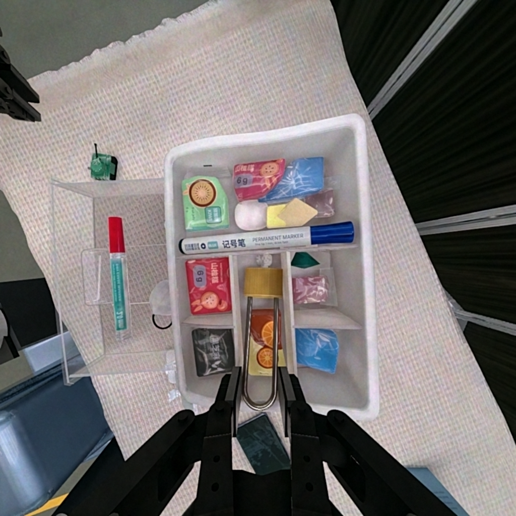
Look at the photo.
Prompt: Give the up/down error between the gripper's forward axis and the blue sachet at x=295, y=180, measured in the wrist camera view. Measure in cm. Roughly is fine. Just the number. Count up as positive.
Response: +16

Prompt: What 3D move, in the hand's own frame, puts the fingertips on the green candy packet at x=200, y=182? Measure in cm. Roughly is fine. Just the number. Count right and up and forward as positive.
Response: [-5, +16, +2]

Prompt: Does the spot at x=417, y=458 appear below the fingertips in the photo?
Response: yes

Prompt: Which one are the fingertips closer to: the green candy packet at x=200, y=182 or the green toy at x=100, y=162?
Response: green candy packet

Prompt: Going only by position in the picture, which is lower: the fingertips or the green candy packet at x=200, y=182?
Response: the fingertips

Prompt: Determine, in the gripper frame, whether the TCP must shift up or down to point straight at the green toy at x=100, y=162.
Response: up

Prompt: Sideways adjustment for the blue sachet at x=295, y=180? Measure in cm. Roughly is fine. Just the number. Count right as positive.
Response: +3

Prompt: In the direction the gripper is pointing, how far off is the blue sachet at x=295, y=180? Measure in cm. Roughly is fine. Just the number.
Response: 2

